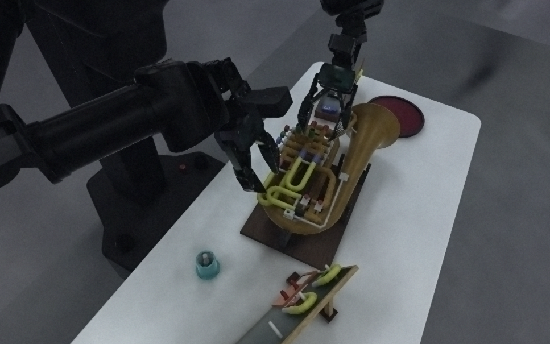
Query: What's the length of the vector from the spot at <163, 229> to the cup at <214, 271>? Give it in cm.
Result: About 67.8 cm.
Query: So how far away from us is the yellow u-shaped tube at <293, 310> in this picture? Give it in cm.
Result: Estimated at 57.6 cm.
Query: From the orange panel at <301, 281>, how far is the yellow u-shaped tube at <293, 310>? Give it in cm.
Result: Close to 16.5 cm.
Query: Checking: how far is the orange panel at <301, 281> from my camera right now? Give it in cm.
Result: Roughly 73.9 cm.
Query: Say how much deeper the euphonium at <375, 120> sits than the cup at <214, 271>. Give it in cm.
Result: It's 15.9 cm deeper.
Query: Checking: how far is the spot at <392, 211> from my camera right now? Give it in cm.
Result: Looks like 91.5 cm.
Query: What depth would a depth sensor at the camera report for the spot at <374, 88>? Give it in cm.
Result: Looks like 123.5 cm.
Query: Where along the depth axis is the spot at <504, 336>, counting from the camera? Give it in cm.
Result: 149.6 cm from the camera.
